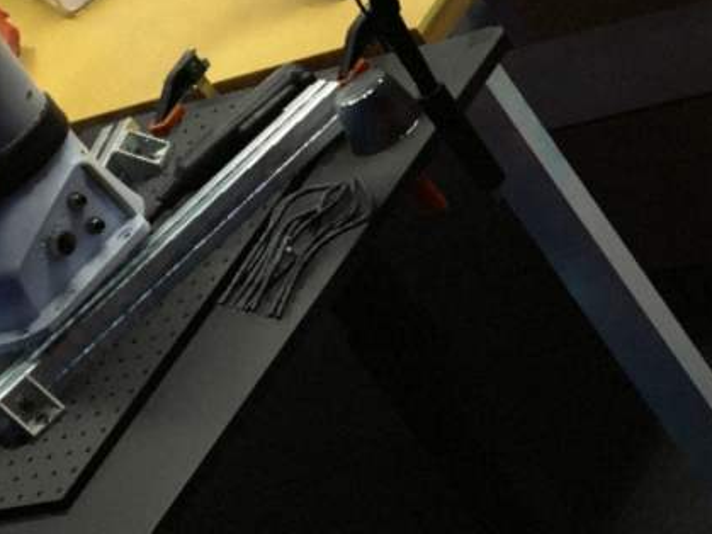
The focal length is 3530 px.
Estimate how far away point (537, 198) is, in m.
3.63
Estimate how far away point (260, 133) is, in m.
3.38
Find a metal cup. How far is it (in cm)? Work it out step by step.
Pixel: (395, 116)
Edge pixels: (344, 130), (406, 89)
Span in pixels = √((406 − 344)² + (130 − 89)²) = 74 px
True span ≈ 6.9 cm
Depth = focal length × true span ÷ span in pixels = 3530 × 6.9 ÷ 74 = 329.1 cm
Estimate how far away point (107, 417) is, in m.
3.09
